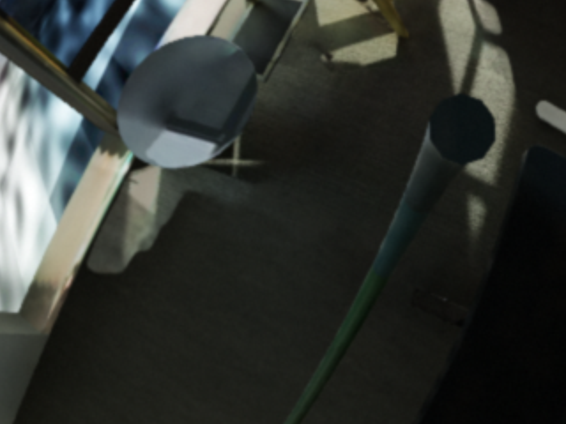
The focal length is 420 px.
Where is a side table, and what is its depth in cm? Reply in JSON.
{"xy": [184, 121], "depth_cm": 117.6}
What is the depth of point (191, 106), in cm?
118.3
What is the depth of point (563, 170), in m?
0.393
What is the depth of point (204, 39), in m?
1.241
